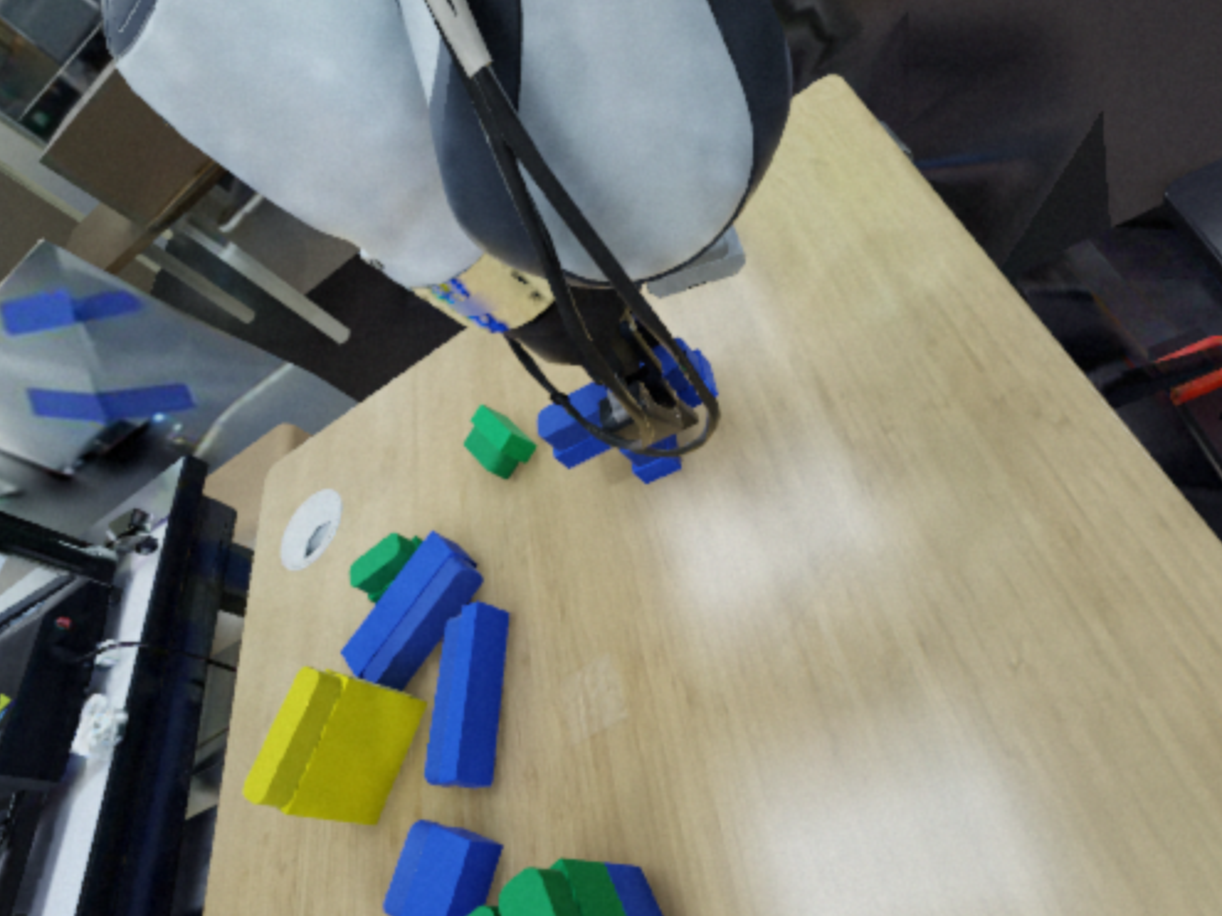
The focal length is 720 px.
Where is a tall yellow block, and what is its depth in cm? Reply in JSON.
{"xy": [297, 769], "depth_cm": 48.9}
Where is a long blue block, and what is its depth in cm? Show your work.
Location: (472, 732)
Endpoints: (457, 784), (476, 600)
Size in pixels = sqrt((476 - 457)^2 + (784 - 600)^2) = 185 px
Real size: about 12.9 cm
Depth = focal length * real size / size in pixels = 720 * 12.9 / 185 = 50.2 cm
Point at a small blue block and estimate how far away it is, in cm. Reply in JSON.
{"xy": [443, 887], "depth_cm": 44.7}
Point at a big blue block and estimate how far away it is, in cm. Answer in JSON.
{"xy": [420, 625], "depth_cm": 56.9}
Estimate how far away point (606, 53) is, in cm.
15.9
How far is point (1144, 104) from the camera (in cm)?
135.9
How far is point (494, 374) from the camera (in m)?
0.714
